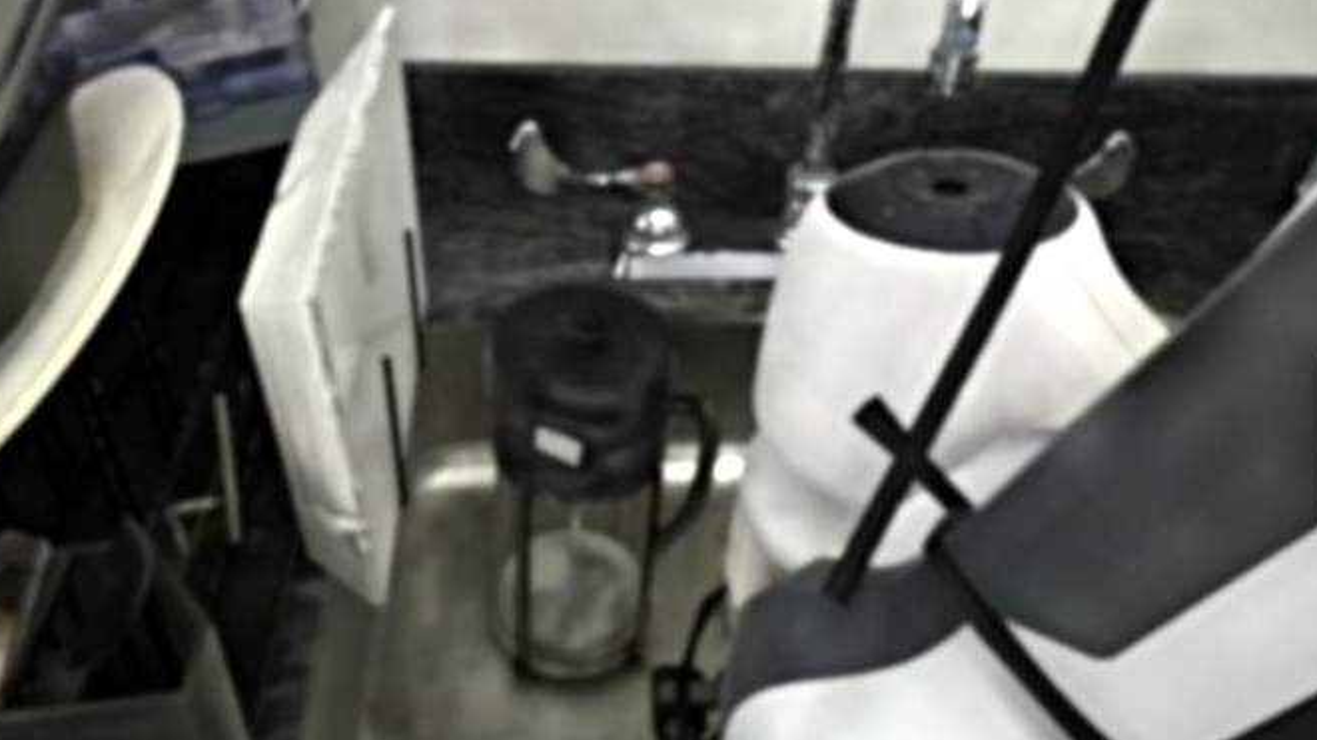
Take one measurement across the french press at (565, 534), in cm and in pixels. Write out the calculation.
True size ≈ 10.4 cm
Edges: (495, 535), (686, 533)
Size in the image = √((686 - 495)² + (535 - 533)²) = 191 px
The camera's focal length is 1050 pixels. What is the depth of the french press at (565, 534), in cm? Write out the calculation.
Depth = focal length × true size / size in the image = 1050 × 10.4 / 191 = 57.2 cm
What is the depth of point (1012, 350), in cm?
27.1
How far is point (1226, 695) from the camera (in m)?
0.150
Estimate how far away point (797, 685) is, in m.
0.218
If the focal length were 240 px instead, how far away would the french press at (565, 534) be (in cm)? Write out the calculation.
Depth = focal length × true size / size in the image = 240 × 10.4 / 191 = 13.1 cm
